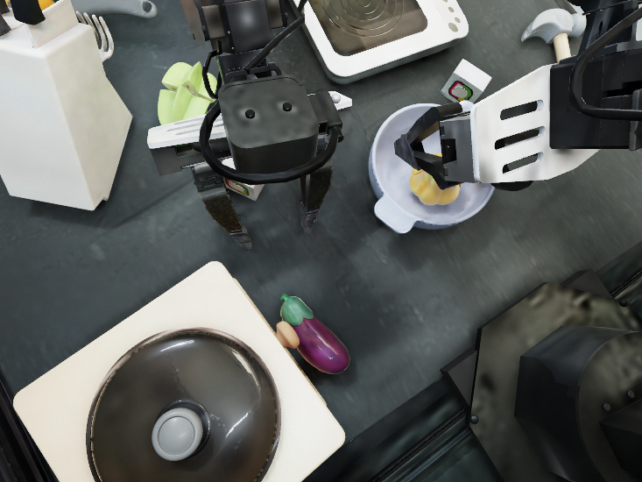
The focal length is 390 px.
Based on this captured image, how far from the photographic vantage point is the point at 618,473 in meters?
0.268

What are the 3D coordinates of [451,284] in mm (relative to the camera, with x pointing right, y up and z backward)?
(133, -44, -396)

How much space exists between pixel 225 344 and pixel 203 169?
12.6 cm

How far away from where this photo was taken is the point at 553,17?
45.1cm

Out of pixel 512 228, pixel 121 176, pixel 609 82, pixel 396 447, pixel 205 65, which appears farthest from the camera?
pixel 512 228

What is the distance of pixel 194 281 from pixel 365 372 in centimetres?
19.2

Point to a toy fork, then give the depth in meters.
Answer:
(102,55), 0.329 meters

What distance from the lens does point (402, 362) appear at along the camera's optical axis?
0.374 meters

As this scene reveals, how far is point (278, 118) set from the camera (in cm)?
20.5

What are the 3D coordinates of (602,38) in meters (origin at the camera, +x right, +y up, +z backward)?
(0.128, 0.092, -0.176)

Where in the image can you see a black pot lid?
[201, 413]

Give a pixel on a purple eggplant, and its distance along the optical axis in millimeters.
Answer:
(324,350), 336 millimeters

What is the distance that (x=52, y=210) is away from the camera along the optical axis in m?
0.372

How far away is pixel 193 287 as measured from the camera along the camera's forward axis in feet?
0.864

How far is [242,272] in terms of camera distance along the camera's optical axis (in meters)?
0.378

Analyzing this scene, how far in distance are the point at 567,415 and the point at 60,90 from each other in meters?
0.438

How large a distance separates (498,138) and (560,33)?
1.178ft

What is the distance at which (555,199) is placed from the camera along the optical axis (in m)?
0.430

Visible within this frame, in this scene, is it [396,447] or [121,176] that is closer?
[396,447]

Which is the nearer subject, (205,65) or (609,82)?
(609,82)
